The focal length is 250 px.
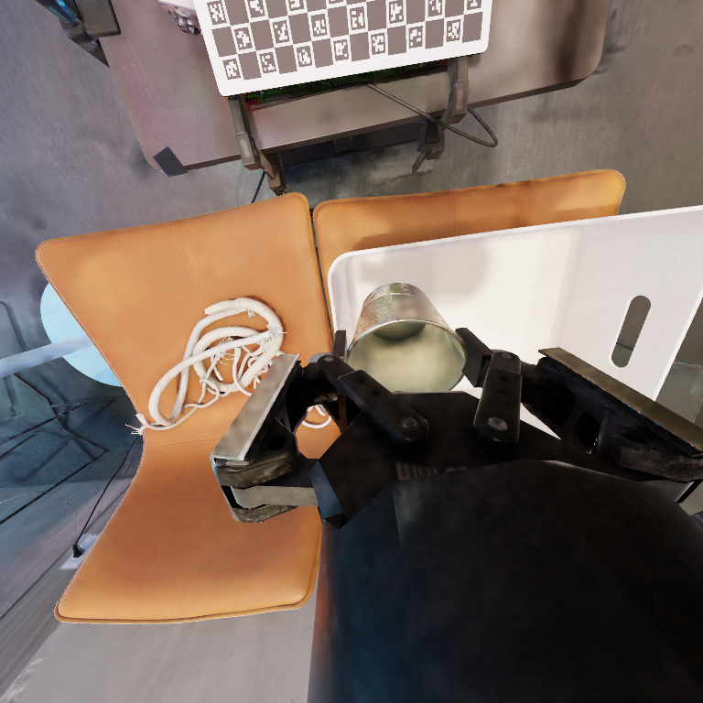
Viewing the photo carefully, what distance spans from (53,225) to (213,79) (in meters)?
1.303

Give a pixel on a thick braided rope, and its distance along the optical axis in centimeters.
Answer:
(211,351), 46.0 centimeters

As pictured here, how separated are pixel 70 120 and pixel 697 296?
5.659 feet

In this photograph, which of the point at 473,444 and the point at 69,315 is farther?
the point at 69,315

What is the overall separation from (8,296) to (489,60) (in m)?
1.943

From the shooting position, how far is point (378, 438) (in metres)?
0.080

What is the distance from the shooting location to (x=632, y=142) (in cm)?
92.5

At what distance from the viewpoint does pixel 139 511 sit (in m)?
0.422

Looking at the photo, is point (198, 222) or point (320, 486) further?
point (198, 222)

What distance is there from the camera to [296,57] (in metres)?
0.272

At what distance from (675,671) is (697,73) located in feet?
5.637

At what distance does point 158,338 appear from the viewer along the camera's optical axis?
0.474 meters

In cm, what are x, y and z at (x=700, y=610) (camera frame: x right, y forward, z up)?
(3.6, 2.6, -2.6)

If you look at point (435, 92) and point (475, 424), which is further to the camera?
point (435, 92)

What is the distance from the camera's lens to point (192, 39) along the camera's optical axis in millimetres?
306

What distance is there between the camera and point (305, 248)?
0.387 m

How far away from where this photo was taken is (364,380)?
0.097m

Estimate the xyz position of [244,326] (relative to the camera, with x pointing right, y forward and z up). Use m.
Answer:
(-0.198, 0.468, 0.047)
